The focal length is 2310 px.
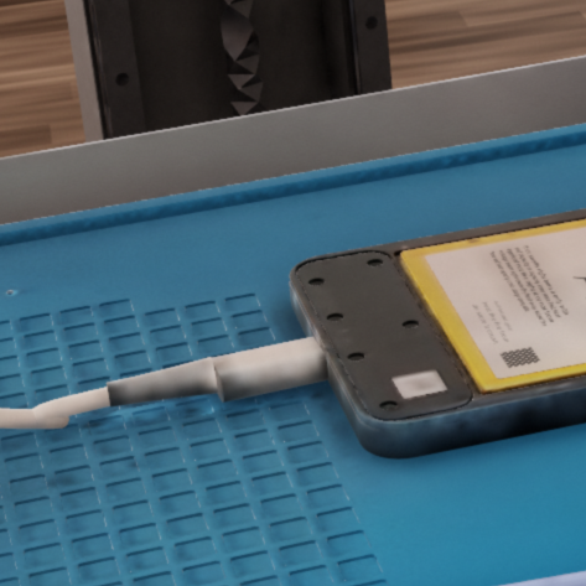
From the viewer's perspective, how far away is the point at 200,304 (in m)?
0.487

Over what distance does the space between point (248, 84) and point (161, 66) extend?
0.143 feet

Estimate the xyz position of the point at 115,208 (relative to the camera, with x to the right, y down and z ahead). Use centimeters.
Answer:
(-4.0, -1.9, 52.7)

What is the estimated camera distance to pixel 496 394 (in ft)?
1.385

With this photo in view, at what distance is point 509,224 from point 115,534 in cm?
12.5

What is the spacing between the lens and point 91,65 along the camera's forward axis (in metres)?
1.029

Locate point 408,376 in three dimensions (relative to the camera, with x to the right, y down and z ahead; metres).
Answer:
(0.022, 0.016, 0.432)

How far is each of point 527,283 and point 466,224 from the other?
0.163ft

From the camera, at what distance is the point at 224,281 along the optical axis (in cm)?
49.5

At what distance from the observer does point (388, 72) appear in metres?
1.072

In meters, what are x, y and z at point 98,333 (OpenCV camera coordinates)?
(-0.040, 0.008, 0.478)

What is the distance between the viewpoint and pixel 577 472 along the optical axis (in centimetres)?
41.0

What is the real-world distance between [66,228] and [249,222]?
41mm

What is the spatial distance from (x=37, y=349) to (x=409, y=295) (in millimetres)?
77

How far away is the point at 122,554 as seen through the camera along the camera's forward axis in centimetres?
40.2

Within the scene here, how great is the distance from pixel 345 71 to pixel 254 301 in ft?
1.977

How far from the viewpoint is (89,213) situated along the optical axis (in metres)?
0.526

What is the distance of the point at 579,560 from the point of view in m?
0.385
